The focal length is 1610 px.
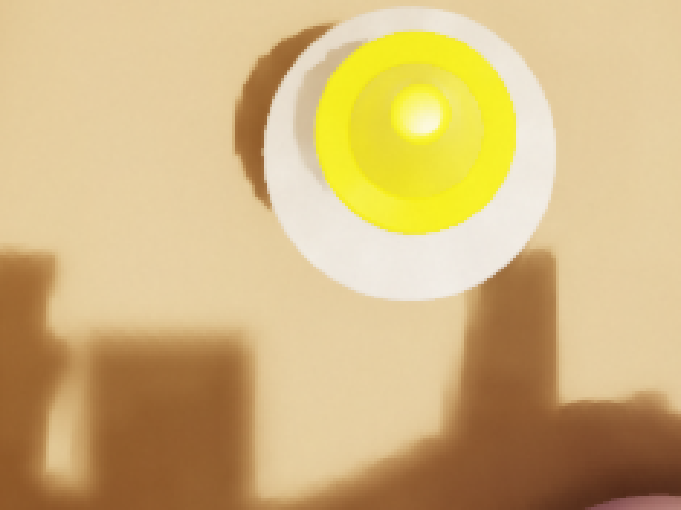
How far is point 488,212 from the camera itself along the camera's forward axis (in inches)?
7.30

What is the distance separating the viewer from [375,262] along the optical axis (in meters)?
0.190

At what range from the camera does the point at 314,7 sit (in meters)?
0.283

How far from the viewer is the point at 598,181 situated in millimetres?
282

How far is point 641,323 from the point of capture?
0.282m

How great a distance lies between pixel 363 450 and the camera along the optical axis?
0.929ft

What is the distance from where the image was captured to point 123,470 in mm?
284
